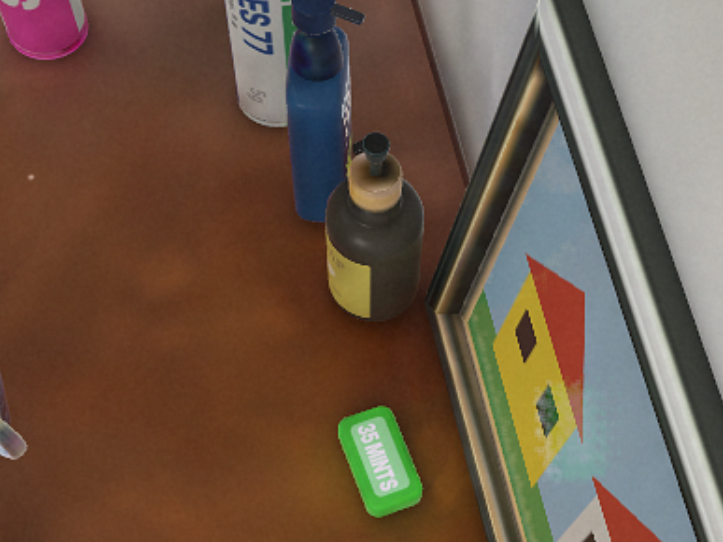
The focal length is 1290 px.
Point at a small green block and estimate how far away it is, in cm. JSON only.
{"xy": [380, 471], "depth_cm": 98.0}
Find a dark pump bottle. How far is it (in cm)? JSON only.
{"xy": [374, 242], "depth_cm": 94.4}
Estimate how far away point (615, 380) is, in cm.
75.5
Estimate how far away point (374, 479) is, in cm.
97.7
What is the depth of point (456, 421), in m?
1.017
